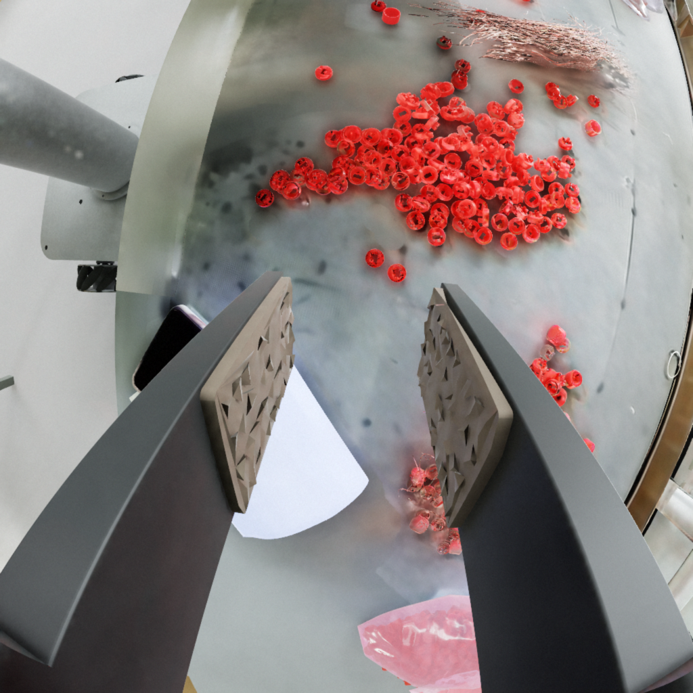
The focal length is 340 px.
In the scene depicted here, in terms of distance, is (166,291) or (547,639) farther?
(166,291)

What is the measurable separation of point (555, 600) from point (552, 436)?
0.02 metres

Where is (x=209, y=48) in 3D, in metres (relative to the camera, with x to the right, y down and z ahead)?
(-0.116, -0.252, 0.193)

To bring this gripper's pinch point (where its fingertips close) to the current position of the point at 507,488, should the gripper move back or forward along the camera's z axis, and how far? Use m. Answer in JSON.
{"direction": "back", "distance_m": 0.047}

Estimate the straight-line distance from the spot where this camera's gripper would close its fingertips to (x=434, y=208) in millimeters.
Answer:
179

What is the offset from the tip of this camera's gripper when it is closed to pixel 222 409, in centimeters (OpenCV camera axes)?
(-1.8, 1.2, -4.2)

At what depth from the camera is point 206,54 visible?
0.638 ft

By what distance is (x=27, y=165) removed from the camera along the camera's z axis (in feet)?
1.09

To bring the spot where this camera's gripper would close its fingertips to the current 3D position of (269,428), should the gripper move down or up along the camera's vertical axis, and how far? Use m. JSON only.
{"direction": "down", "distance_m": 0.019}

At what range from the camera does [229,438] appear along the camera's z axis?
0.04 meters

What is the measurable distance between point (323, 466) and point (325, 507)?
31 millimetres

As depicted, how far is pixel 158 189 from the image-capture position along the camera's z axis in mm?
220

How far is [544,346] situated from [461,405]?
0.24m

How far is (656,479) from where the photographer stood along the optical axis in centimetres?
25.3

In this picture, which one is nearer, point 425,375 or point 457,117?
point 425,375

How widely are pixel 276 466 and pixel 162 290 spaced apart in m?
0.16

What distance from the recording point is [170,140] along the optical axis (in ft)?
0.69

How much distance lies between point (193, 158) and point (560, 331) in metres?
0.32

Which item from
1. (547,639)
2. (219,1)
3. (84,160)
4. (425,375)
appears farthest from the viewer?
(84,160)

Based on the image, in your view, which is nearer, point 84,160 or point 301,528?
point 301,528

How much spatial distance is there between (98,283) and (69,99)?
0.59 metres

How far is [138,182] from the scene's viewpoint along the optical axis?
0.714ft

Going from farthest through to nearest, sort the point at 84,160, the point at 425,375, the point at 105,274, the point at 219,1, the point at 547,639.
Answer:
the point at 105,274, the point at 84,160, the point at 219,1, the point at 425,375, the point at 547,639

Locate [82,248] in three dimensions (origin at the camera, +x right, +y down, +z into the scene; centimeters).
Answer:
(-65.1, -24.1, 64.0)

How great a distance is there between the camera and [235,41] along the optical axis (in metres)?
0.19

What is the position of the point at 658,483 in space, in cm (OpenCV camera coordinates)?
(35.6, 15.7, 25.0)

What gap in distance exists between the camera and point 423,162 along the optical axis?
0.690 ft
